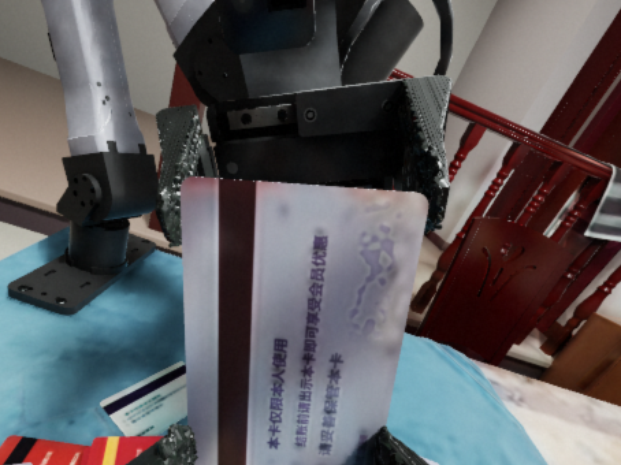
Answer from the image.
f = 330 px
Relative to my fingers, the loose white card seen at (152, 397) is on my left.
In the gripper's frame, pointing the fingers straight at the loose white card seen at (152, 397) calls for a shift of 0.120 meters left and 0.112 meters down.
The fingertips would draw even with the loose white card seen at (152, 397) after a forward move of 0.172 meters.
